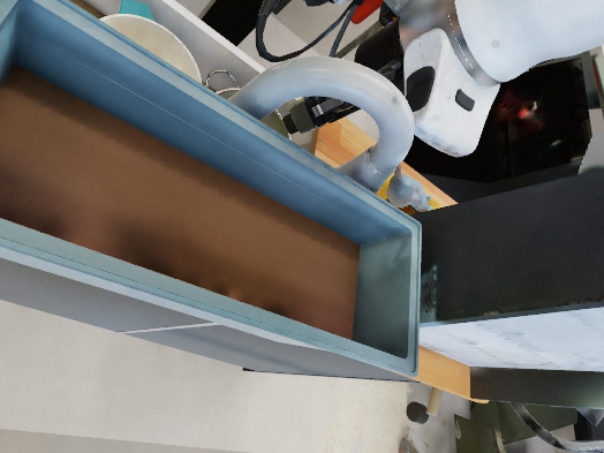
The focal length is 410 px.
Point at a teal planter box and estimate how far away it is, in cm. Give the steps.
Position in the image: (160, 170)
Edges: (125, 295), (242, 109)
Span in pixels = √((242 - 125)² + (295 - 109)²) = 220 px
Physical span ≈ 11.7 cm
Depth = focal length · physical span / span in pixels = 410 · 11.7 / 220 = 21.8 cm
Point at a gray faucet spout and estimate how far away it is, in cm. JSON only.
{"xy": [398, 122], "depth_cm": 21.4}
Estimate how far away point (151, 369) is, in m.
0.867
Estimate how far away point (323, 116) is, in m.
0.368
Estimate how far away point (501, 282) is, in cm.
25.2
